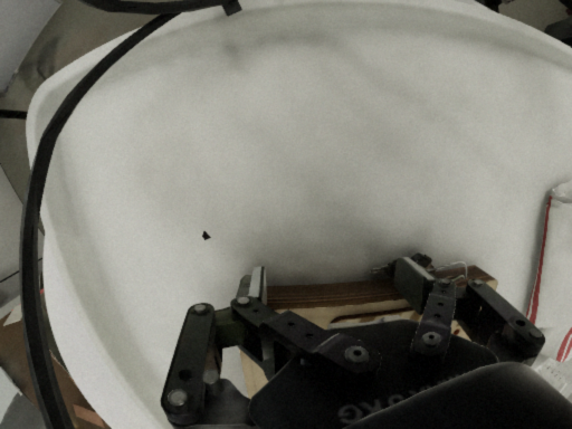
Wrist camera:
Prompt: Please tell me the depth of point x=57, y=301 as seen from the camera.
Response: 7.0 inches

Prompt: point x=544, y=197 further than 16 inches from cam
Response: No

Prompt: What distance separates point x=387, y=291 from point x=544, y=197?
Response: 8.2 inches

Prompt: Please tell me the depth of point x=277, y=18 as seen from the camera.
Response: 4.6 inches

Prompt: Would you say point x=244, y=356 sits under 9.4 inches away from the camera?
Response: Yes

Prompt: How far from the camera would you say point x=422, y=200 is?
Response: 6.3 inches

